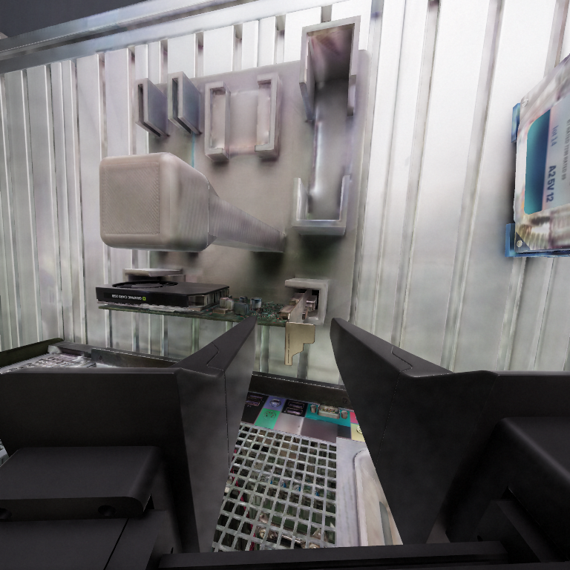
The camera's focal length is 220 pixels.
Prompt: Depth of pixel [320, 200] from the viewer in cm?
Response: Looks like 18.9 cm.

Prompt: Camera distance of the gpu at [271, 313] in cm?
Response: 15.7 cm, roughly.

Prompt: Say which is nearer to the lens: pixel [300, 242] or pixel [187, 272].
Response: Pixel [300, 242] is the nearer one.

Prompt: Estimate the distance that separates the gpu at [271, 313] and pixel [300, 242]. I need it in cm.
Response: 7.4 cm

